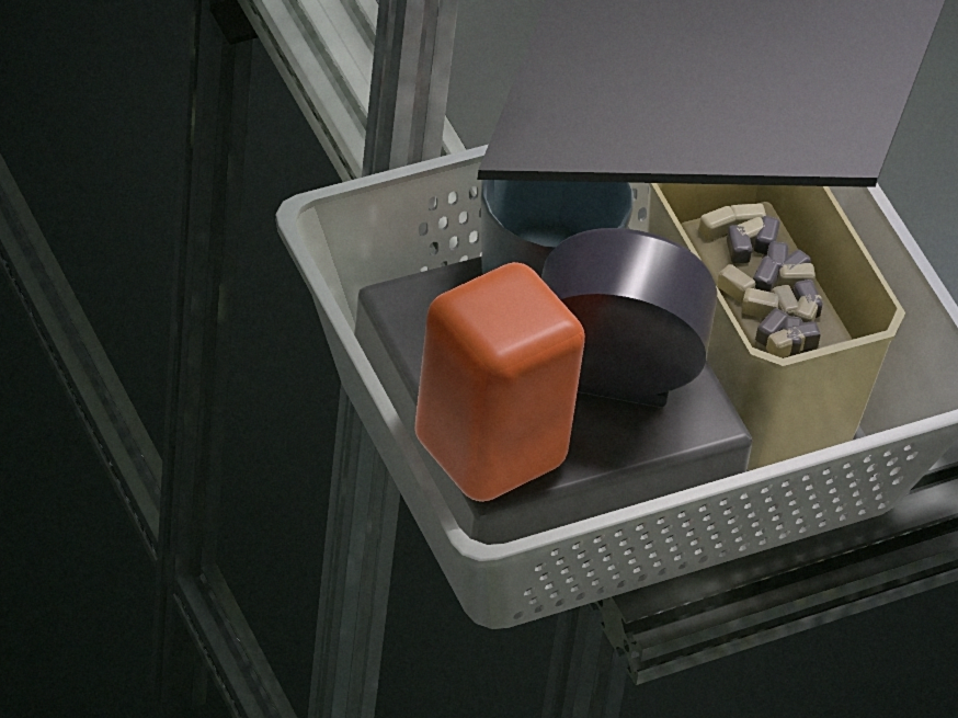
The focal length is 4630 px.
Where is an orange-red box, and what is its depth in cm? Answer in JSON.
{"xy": [520, 367], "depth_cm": 214.6}
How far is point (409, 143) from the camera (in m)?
2.369
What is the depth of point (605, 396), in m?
2.267
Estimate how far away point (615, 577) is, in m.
2.264
